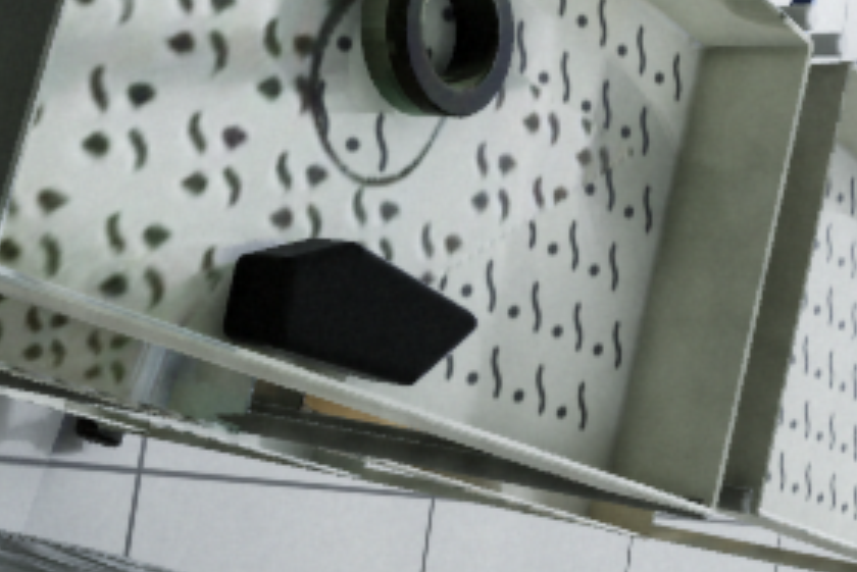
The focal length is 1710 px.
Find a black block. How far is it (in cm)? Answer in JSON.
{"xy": [319, 282], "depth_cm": 48.7}
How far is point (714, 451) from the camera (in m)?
0.64
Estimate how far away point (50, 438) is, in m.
1.38
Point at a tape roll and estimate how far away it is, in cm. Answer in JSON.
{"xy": [408, 71], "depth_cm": 52.0}
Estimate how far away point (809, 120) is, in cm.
70.1
